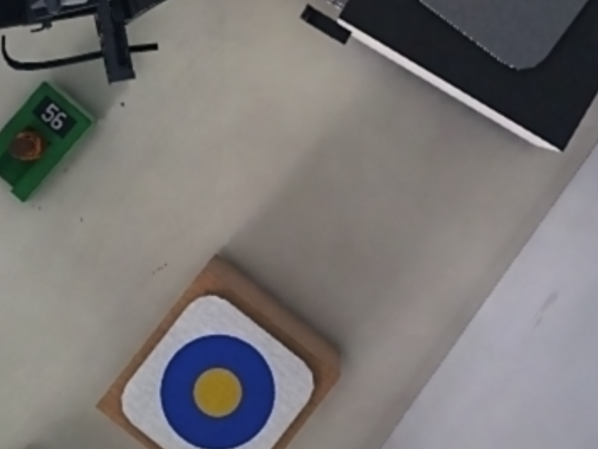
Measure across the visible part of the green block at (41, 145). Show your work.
Real size: about 5.9 cm
Endpoints: (10, 119), (62, 163)
Size in pixels = sqrt((62 - 10)^2 + (163 - 119)^2) = 68 px
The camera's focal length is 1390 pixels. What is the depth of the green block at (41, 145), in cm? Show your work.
Distance = focal length * real size / size in pixels = 1390 * 5.9 / 68 = 120.6 cm
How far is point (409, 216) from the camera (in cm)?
122.6
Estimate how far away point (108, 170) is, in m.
1.226
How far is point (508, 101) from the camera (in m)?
1.060
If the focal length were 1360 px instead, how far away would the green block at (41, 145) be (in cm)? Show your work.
Distance = focal length * real size / size in pixels = 1360 * 5.9 / 68 = 118.0 cm
